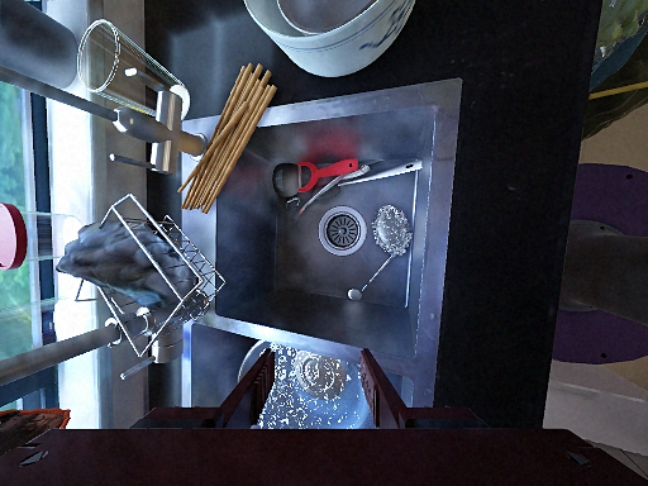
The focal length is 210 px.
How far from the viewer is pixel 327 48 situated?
20.0cm

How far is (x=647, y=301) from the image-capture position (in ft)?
1.139

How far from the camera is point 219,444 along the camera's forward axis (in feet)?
0.196

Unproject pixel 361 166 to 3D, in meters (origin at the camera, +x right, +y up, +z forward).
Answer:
(0.079, 0.162, 0.453)

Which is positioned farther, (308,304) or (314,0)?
(308,304)

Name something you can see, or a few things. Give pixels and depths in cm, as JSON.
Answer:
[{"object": "silver tap", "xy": [171, 103], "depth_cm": 30.1}, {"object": "wire caddy", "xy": [133, 322], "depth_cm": 27.8}, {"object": "steel scourer", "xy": [386, 225], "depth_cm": 42.6}]

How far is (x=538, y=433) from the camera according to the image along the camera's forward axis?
6.4 centimetres

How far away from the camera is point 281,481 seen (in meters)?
0.050

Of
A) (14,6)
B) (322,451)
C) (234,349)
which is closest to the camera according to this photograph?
(322,451)

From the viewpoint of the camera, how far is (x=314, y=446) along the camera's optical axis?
2.34 inches

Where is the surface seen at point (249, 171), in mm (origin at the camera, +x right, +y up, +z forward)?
(-148, 143, 430)

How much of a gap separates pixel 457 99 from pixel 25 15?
54.1 centimetres

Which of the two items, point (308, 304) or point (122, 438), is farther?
point (308, 304)

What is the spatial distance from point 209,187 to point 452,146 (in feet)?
1.143

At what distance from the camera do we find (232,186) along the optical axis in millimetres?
388

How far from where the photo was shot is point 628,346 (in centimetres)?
57.1

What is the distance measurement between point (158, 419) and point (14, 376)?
257 mm

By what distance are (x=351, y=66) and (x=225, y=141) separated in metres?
0.212
